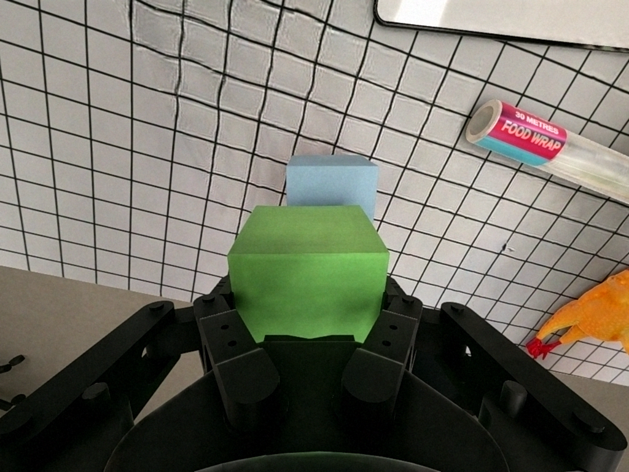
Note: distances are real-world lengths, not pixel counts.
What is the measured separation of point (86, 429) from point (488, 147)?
375mm

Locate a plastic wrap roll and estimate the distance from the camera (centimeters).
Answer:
(545, 141), 27.3 centimeters

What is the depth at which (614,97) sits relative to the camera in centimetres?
29.9

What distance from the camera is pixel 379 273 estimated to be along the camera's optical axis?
11.4cm

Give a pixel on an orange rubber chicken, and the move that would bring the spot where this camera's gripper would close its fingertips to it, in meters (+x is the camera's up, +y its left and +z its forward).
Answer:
(608, 323), offset (-0.103, -0.441, 0.222)

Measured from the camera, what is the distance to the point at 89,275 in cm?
38.3

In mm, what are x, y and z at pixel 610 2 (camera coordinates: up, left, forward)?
(239, -304, 259)

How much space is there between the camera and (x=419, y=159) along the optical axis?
32.3 cm

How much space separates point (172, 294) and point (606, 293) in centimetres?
67.2

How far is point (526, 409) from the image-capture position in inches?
2.57

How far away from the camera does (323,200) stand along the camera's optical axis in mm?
198

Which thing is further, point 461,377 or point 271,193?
point 271,193

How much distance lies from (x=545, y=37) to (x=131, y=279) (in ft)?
2.000

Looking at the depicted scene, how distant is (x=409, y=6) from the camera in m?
0.257

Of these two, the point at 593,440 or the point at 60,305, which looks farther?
the point at 60,305

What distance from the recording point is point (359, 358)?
64mm

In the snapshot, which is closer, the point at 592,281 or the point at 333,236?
the point at 333,236

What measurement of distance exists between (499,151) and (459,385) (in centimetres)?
30.0

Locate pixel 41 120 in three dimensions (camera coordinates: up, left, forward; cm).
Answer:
(13.6, 32.1, 29.6)
